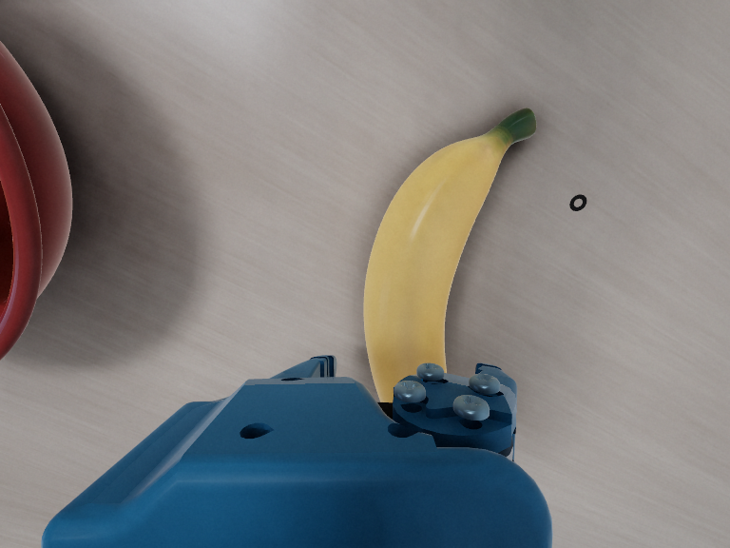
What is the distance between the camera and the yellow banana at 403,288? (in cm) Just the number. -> 11.8
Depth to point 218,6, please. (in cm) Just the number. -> 11.6
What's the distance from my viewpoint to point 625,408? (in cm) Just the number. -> 18.6
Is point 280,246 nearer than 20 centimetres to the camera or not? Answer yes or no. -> Yes.
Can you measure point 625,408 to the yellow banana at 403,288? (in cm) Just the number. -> 16.5
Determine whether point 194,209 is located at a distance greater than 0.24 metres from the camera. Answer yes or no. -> No.
